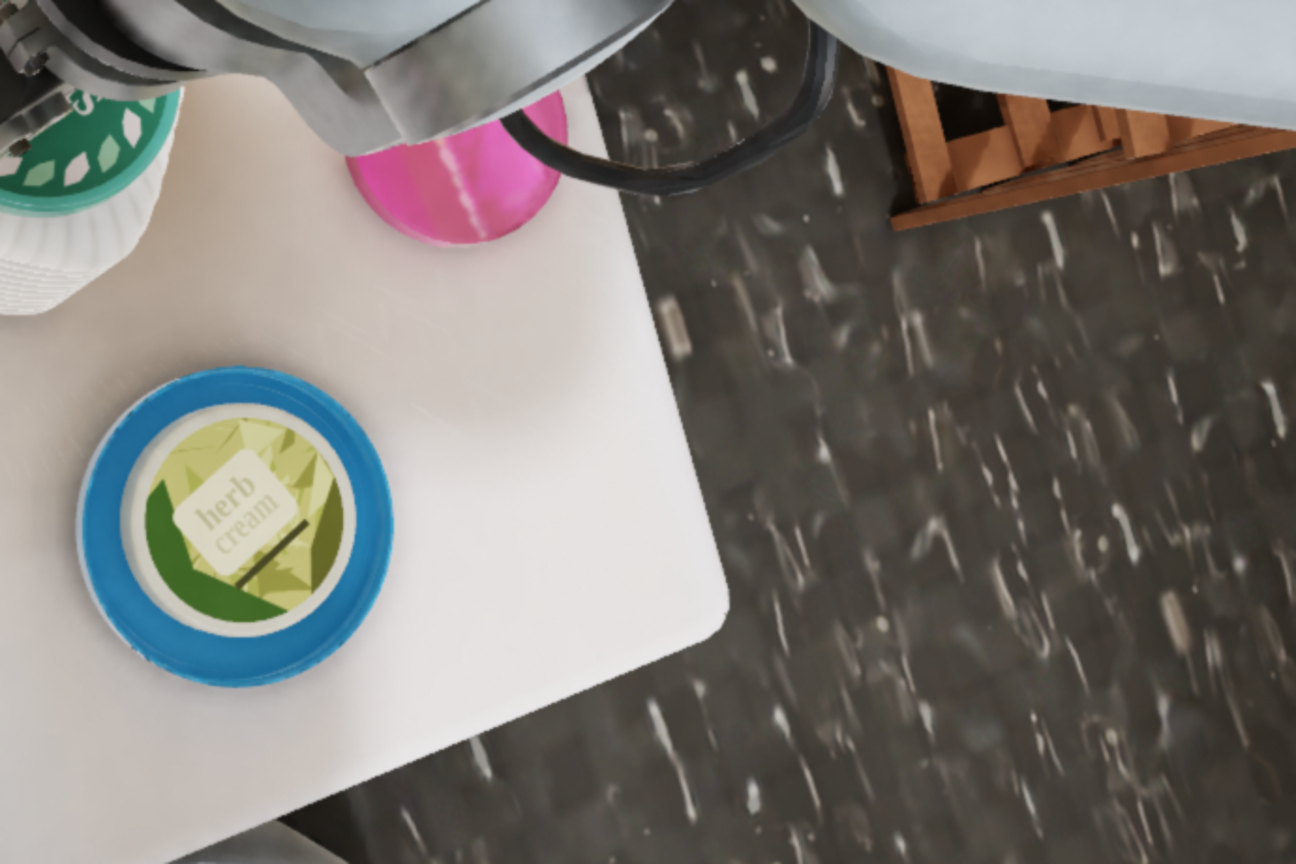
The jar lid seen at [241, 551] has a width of 9.8 cm.
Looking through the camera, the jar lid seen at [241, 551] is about 79.5 cm away.
